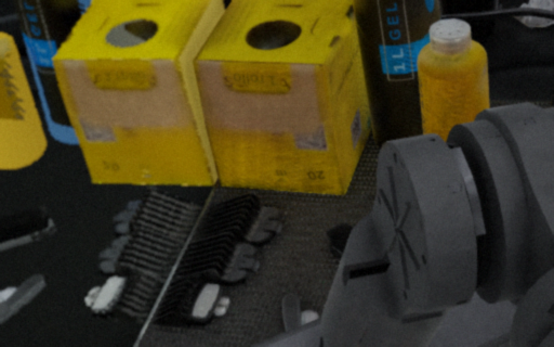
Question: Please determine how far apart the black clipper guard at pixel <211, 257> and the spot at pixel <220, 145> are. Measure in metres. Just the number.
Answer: 0.112

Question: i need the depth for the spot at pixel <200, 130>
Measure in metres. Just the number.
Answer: 1.205

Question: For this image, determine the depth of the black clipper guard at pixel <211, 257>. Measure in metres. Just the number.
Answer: 1.151

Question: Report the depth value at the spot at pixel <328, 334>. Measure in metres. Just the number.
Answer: 0.602

